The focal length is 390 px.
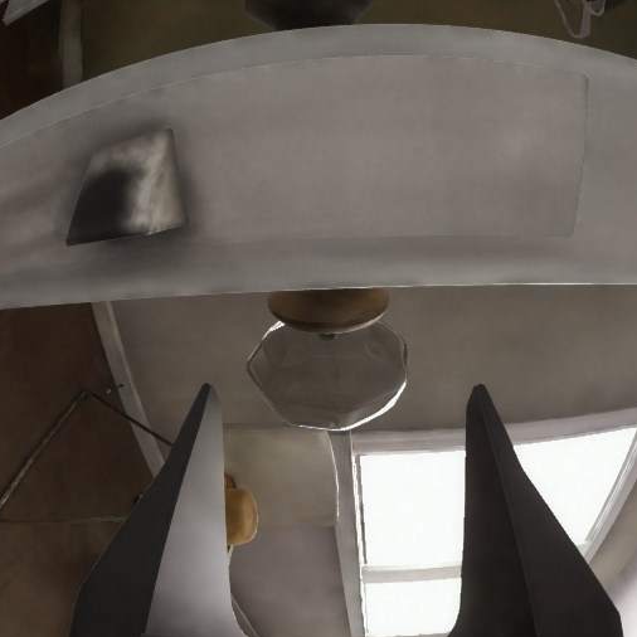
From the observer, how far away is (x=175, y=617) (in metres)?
0.07

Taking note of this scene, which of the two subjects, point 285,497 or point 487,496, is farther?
point 285,497

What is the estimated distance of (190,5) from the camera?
0.80m

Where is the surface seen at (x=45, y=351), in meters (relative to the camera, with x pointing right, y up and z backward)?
(-0.793, -0.094, -0.939)

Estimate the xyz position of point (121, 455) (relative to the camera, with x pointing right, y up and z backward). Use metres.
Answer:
(-0.736, -0.497, -1.257)

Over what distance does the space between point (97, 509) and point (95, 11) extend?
159.7 cm

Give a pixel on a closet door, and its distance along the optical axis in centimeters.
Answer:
(86, 203), 4.2 centimeters

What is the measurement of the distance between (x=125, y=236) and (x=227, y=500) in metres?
0.97

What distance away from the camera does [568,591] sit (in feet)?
0.18

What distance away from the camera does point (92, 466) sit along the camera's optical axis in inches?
42.71

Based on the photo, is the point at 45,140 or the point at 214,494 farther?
the point at 214,494

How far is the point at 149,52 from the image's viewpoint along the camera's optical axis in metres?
0.86

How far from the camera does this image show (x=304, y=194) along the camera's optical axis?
0.05 metres

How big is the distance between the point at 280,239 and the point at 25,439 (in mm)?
1155

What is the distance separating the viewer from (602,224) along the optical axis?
43 mm

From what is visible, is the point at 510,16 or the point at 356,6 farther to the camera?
the point at 510,16

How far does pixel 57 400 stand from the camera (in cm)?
96.8

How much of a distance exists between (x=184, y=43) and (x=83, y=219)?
115.2cm
